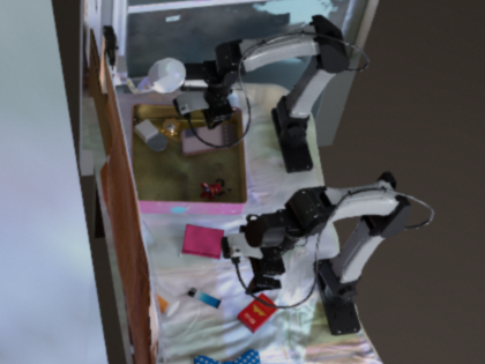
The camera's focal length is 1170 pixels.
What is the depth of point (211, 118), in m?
2.846
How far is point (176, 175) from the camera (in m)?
2.996
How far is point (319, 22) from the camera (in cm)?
270.7
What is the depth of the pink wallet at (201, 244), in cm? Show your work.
Actual size ≈ 7.1 cm
Edge pixels: (200, 256), (205, 227)
Size in the image = √((205 - 200)² + (256 - 227)²) = 29 px
Depth = focal length × actual size / size in the image = 1170 × 7.1 / 29 = 286.4 cm
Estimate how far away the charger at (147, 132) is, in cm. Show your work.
Actual size ≈ 9.5 cm
Edge pixels: (138, 123), (163, 148)
Size in the image = √((163 - 138)² + (148 - 123)²) = 35 px
Depth = focal length × actual size / size in the image = 1170 × 9.5 / 35 = 317.6 cm
